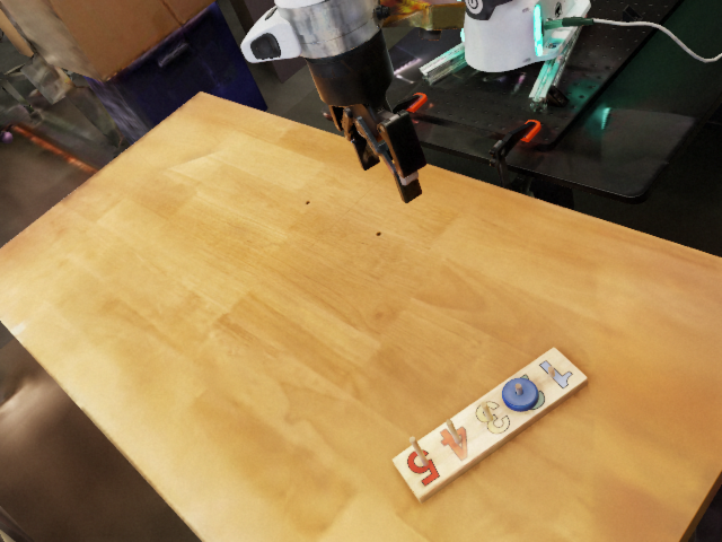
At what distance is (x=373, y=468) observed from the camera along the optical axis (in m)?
0.726

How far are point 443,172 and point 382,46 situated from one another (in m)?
0.425

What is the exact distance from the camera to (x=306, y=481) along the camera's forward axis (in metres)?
0.740

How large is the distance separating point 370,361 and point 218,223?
42.6cm

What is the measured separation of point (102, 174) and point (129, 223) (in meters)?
0.211

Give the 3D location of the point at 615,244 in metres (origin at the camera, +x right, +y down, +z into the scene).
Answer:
(0.312, -0.032, 0.828)

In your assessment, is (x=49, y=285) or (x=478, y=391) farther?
(x=49, y=285)

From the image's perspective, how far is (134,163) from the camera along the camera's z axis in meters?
1.335

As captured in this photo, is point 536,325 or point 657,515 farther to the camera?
point 536,325

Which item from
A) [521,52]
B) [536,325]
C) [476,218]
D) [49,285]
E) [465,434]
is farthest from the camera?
[49,285]

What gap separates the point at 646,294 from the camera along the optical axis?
0.766m

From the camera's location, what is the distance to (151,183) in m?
1.263

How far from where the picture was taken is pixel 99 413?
35.67 inches

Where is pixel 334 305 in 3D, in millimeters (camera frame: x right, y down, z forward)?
(-36, 46, 906)

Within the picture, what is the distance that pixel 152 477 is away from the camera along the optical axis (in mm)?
809

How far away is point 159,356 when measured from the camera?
3.100 feet

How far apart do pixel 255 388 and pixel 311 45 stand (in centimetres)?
44.4
